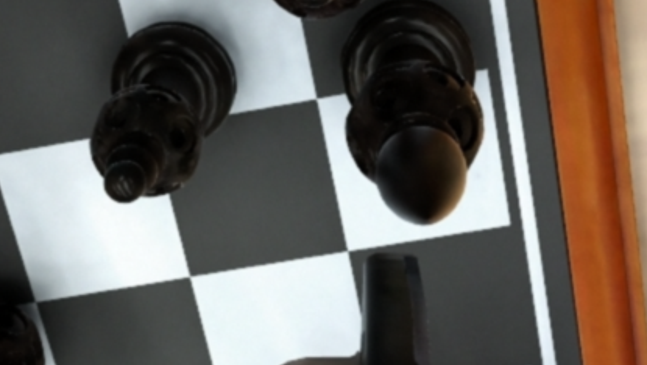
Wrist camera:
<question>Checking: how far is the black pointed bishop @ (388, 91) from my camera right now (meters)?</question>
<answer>0.21</answer>
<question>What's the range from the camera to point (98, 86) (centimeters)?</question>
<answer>27</answer>
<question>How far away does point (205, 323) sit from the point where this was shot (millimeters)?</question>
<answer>288</answer>
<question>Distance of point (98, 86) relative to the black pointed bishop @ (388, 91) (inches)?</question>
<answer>3</answer>
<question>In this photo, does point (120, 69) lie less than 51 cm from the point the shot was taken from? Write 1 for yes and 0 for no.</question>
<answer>1</answer>
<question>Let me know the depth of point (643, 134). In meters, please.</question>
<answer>0.29</answer>
